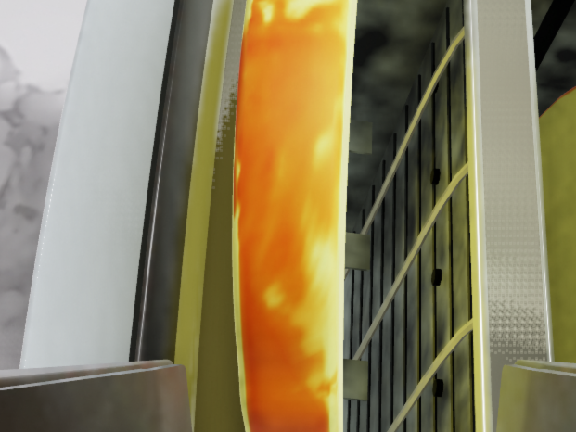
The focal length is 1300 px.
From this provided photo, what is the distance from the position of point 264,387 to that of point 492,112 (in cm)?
8.8

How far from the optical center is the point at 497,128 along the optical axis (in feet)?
0.668

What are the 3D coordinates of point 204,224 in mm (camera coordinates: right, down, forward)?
(-12, 1, 186)

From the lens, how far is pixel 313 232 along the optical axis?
12.2cm

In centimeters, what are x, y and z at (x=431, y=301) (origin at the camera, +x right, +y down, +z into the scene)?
(2.6, 1.6, 23.6)

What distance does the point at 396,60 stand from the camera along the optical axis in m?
0.272

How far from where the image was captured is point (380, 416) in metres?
0.267

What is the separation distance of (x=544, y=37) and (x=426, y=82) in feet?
0.084

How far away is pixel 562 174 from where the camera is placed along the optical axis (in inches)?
9.23

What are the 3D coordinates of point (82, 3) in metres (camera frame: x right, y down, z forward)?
(-0.065, -0.068, 0.416)

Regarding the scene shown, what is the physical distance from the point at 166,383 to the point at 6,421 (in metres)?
0.045

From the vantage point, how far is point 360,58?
0.892ft

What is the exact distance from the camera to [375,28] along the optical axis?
10.36 inches

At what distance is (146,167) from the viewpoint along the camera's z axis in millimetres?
189

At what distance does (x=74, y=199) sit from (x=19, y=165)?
0.203m

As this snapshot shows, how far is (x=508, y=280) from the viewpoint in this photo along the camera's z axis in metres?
0.190
